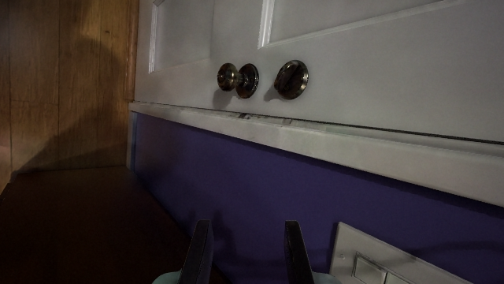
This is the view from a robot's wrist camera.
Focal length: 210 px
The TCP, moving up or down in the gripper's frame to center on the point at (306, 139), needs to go 29 mm down.
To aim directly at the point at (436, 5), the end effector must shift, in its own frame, up.
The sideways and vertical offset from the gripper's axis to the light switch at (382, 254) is 147 mm right and 119 mm down.
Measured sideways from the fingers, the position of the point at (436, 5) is 188 mm right.
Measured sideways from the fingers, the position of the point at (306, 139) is 79 mm right.
